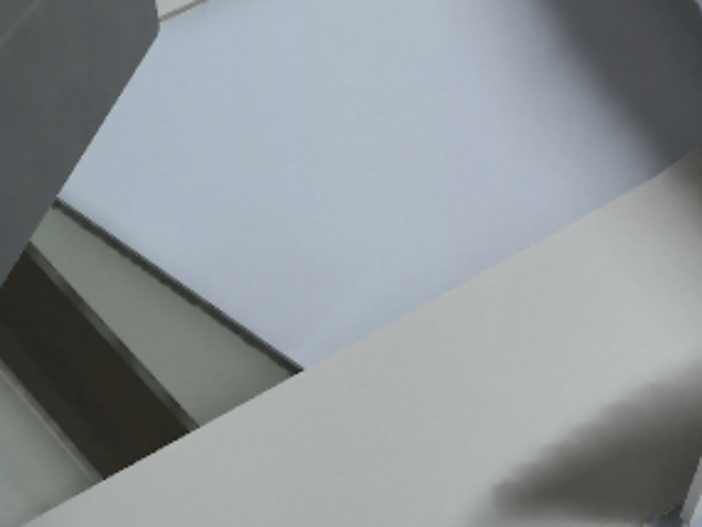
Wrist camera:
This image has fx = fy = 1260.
Query: does the camera sit more than 0.3 metres from the spot at pixel 395,316
Yes or no?
Result: No
Query: How far does the camera sit from the spot at pixel 190,213? Use a full sentence.
Result: The spot at pixel 190,213 sits 0.276 metres from the camera.
Query: please estimate depth for the spot at pixel 663,373
Use a full sentence.
Result: The z-distance from the camera to the spot at pixel 663,373 is 0.244 metres.
Query: distance camera the spot at pixel 301,84
Use a full sentence.
Result: Along the camera's viewing axis, the spot at pixel 301,84 is 0.288 metres out.
